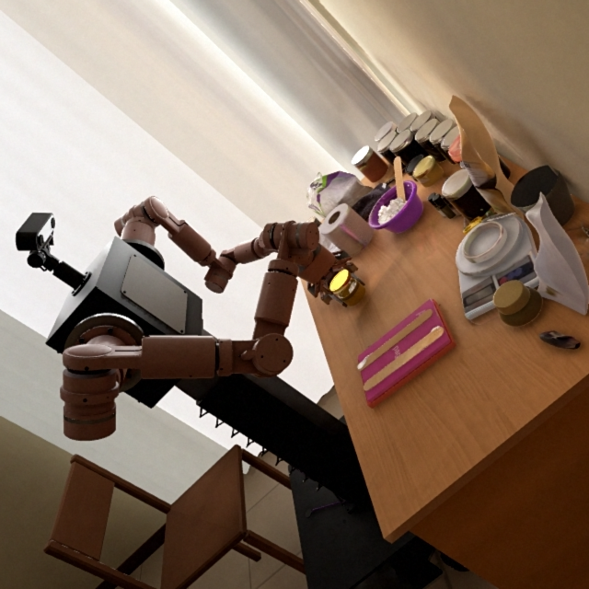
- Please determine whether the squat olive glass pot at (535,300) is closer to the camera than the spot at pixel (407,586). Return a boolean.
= True
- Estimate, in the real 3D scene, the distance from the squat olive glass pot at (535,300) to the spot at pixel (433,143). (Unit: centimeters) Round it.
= 65
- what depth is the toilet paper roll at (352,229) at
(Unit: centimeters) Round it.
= 160
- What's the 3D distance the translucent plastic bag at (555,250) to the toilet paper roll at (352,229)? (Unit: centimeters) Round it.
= 75
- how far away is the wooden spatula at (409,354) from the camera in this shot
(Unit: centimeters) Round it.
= 115
